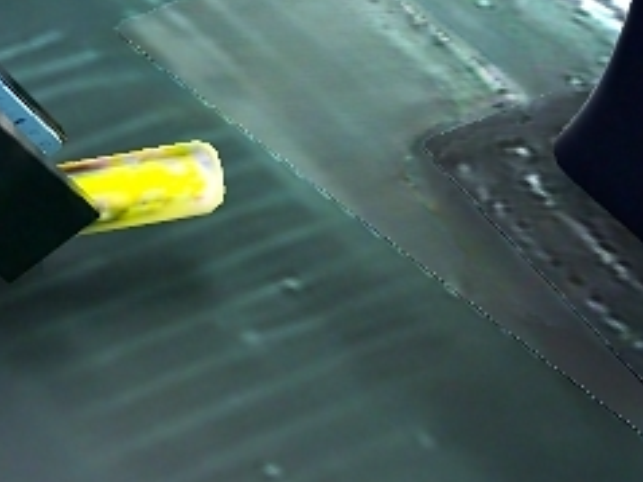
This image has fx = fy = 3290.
Query: What distance separates the spot at x=474, y=152 from the spot at x=587, y=208? Give it in millimeters.
Result: 29
Query: How far are the spot at x=622, y=227 and the spot at x=609, y=92 from each other? Give it in millimeters.
Result: 29
Query: From the camera, how far is the spot at x=488, y=254? Give it in millimeters.
Result: 703
